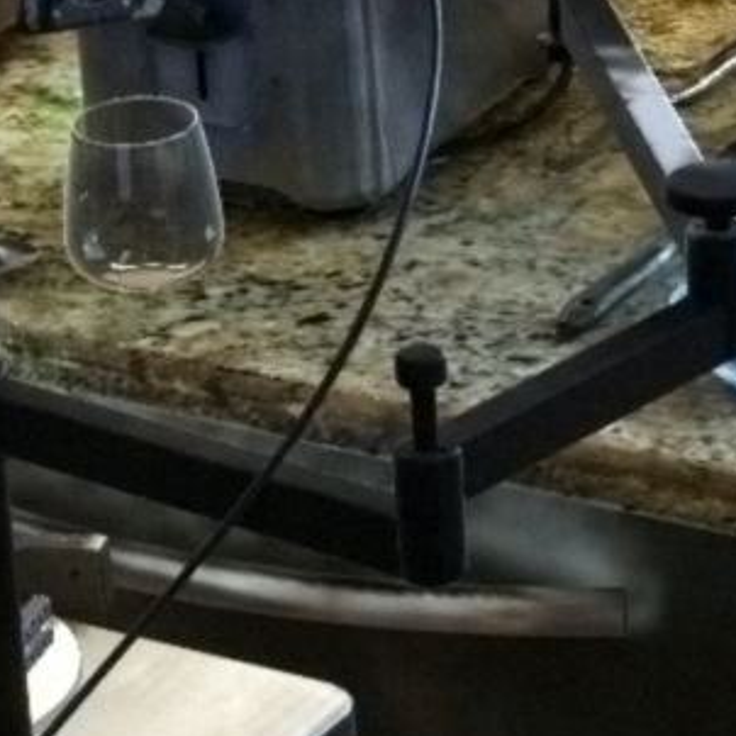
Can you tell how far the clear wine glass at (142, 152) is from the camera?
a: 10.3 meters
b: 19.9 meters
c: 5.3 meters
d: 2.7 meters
d
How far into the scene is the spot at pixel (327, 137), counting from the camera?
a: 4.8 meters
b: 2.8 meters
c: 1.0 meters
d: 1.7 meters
b
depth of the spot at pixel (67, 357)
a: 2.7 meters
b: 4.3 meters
a
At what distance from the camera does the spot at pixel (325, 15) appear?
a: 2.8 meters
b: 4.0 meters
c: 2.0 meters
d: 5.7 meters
a
